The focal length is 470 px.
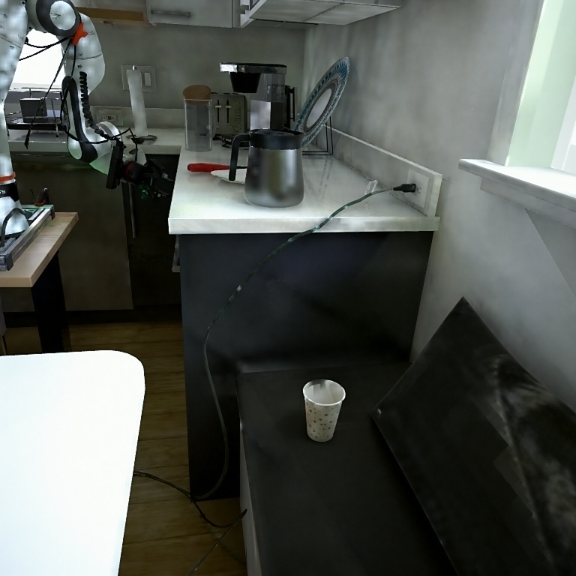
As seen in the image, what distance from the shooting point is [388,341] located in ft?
4.332

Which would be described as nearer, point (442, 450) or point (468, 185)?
point (442, 450)

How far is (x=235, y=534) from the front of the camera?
4.432 ft

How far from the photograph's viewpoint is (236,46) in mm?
2487

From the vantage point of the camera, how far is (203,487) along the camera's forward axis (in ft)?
4.681

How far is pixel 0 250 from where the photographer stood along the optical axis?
4.081 feet

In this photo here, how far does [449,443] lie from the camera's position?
0.803m

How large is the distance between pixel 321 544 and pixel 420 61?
1.172 meters

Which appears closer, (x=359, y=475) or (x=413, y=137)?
(x=359, y=475)

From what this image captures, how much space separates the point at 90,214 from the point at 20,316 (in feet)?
2.232

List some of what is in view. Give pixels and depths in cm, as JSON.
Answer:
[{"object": "coffee maker", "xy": [262, 91], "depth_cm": 211.2}, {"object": "steel carafe", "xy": [267, 164], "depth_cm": 111.7}, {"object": "paper cup", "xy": [327, 397], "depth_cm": 104.9}, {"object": "blue patterned round tray", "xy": [334, 87], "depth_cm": 183.3}]

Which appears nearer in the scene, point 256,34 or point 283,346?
point 283,346

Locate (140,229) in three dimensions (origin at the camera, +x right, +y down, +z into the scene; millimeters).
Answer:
(-687, -274, 2174)

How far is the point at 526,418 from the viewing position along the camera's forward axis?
710 mm

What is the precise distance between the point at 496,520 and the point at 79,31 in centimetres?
151.4

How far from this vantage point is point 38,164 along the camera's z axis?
193.7 centimetres

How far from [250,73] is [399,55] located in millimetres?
817

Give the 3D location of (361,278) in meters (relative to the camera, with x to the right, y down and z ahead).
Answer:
(0.193, -0.024, 1.219)
